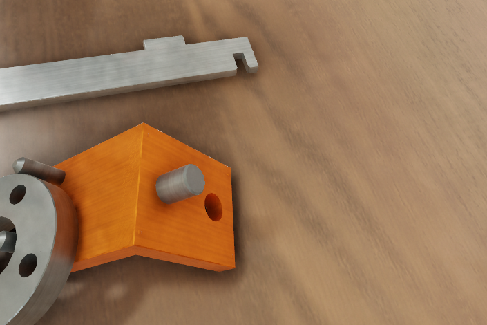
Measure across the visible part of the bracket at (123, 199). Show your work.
Real size ≈ 4.1 cm
Endpoints: (123, 132), (123, 257)
Size in the image = 257 − 132 = 125 px
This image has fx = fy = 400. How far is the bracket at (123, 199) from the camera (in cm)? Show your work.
Depth = focal length × real size ÷ size in the image = 400 × 4.1 ÷ 125 = 13.1 cm
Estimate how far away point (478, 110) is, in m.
0.209
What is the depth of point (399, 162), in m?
0.186
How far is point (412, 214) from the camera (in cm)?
17.3
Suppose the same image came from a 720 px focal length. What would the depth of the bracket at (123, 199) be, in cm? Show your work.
Depth = focal length × real size ÷ size in the image = 720 × 4.1 ÷ 125 = 23.6 cm
